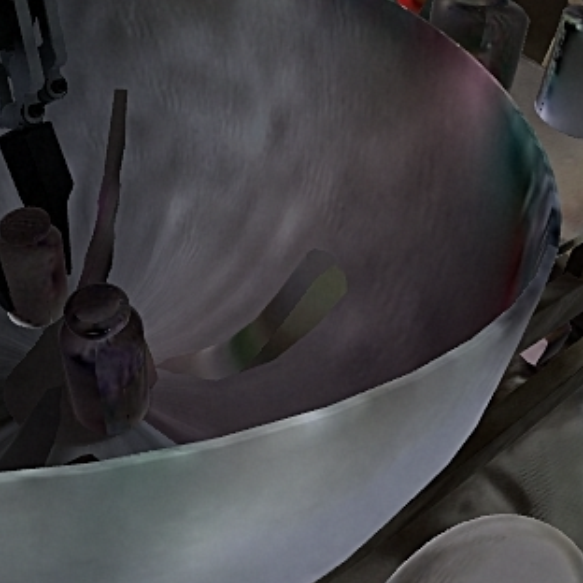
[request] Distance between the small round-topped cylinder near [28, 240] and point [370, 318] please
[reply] Roughly 118 millimetres
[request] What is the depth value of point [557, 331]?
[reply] Roughly 498 millimetres
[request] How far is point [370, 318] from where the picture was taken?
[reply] Roughly 231 millimetres
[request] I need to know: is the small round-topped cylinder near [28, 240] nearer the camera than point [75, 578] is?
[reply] No
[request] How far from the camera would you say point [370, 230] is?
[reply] Roughly 238 millimetres
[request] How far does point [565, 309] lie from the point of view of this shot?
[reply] Roughly 465 millimetres
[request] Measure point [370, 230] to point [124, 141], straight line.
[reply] Roughly 146 millimetres
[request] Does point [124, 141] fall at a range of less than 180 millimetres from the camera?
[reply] No
